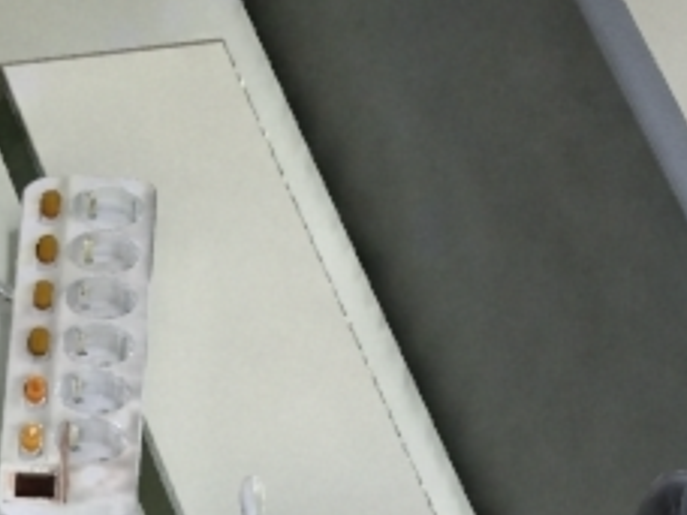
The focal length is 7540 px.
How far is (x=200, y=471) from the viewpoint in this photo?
3.98 m

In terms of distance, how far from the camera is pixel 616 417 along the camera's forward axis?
144.91 inches

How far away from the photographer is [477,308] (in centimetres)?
392.9

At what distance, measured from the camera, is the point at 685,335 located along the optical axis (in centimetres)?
353.5

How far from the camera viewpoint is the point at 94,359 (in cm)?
402.0

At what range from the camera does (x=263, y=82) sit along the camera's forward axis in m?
4.28

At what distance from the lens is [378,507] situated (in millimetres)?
3963

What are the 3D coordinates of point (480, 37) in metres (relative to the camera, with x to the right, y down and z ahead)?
(0.070, -0.112, 3.843)

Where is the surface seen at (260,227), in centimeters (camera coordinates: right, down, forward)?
(-4.6, -1.7, 416.5)

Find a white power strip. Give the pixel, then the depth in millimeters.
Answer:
(88, 396), 3994 millimeters

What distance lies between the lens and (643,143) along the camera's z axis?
3.56 meters
